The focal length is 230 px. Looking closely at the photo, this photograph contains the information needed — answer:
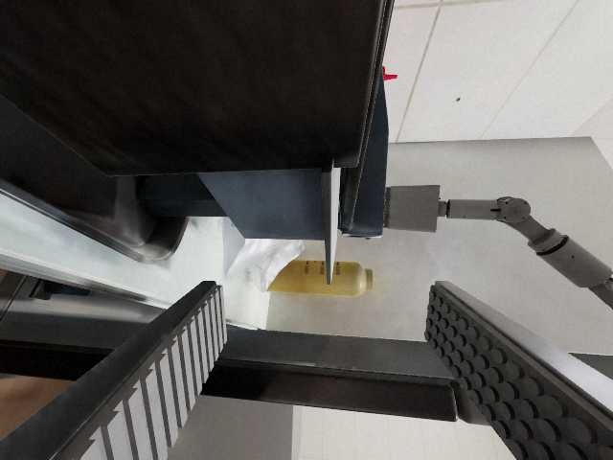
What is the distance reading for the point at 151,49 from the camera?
4.3cm

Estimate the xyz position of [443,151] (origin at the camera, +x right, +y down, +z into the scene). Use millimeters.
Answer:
(447, -254, 753)

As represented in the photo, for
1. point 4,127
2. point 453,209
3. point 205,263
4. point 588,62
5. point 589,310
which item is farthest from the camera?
point 588,62

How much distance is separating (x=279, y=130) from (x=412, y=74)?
71.4cm

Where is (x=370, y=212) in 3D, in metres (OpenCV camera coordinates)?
(0.054, -0.015, 0.197)

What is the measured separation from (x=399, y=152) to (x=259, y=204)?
0.753 m

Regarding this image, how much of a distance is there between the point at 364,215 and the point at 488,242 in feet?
1.939

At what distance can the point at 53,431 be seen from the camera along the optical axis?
3.2 cm

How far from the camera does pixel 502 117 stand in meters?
0.685

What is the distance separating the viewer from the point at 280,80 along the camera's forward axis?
0.156ft

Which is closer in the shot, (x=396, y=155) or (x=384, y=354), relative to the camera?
(x=384, y=354)

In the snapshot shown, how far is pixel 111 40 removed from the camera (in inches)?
1.66

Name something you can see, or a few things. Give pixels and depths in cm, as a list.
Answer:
- long black panel (367,391): 52.6 cm

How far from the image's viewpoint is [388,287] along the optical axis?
581mm

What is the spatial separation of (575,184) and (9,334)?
1671 mm

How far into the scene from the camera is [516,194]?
659mm

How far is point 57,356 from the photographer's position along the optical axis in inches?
24.60

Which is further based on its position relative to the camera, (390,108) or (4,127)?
(390,108)
